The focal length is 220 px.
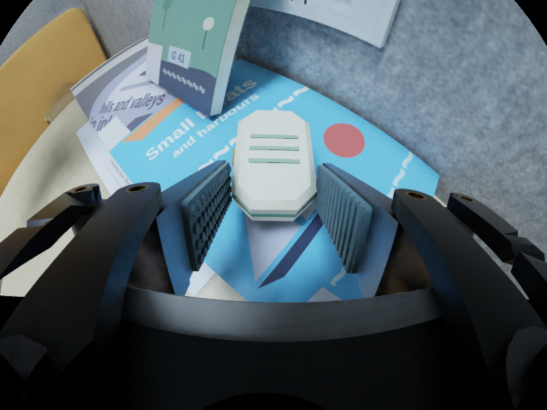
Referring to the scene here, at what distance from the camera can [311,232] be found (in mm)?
140

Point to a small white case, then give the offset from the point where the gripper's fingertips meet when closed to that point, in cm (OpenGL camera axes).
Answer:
[278,189], offset (0.2, -0.4, 1.0)

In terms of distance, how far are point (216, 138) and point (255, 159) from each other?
0.080 metres

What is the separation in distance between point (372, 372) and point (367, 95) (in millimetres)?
205

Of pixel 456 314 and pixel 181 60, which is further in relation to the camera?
pixel 181 60

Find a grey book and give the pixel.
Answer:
(127, 87)

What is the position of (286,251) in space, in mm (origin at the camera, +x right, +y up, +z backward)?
(8, -29, -134)

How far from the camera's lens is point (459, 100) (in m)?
0.106

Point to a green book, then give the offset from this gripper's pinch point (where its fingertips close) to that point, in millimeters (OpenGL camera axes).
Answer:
(185, 58), offset (-79, 121, -42)

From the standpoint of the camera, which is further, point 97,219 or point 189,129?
point 189,129

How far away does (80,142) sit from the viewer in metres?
0.203

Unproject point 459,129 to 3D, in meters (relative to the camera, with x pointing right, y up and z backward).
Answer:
(0.148, 0.060, -0.121)

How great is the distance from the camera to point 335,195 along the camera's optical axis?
7.7 cm

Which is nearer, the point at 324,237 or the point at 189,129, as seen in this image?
the point at 324,237

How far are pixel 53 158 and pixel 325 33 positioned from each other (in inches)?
14.73

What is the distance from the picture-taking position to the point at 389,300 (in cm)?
2.1

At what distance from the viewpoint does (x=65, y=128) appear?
217 mm

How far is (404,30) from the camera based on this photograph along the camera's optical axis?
0.098 m

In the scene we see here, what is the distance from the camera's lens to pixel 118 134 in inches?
6.83

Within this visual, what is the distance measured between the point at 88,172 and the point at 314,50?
27.1 cm
